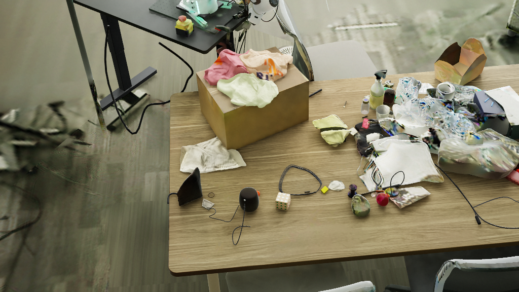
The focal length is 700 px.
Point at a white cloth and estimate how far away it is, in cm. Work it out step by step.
Position in the image: (209, 159)
Edges: (179, 159), (237, 150)
Size in the image = sqrt((237 - 179)^2 + (159 - 150)^2) = 59 px
True size: about 28.5 cm
Distance from the camera = focal length * true size / size in the image = 700 * 28.5 / 59 = 338.1 cm
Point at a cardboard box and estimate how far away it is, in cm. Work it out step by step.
Position in the image: (260, 122)
Edges: (200, 110), (308, 102)
Size in the image = sqrt((308 - 200)^2 + (110 - 102)^2) = 108 px
True size: about 56.7 cm
Distance from the camera = focal length * true size / size in the image = 700 * 56.7 / 108 = 367.5 cm
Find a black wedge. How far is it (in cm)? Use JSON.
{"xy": [193, 186], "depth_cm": 319.0}
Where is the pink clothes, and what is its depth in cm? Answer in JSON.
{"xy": [232, 66], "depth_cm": 346.1}
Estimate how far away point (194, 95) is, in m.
3.824
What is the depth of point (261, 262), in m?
3.001
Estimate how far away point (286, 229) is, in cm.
312.7
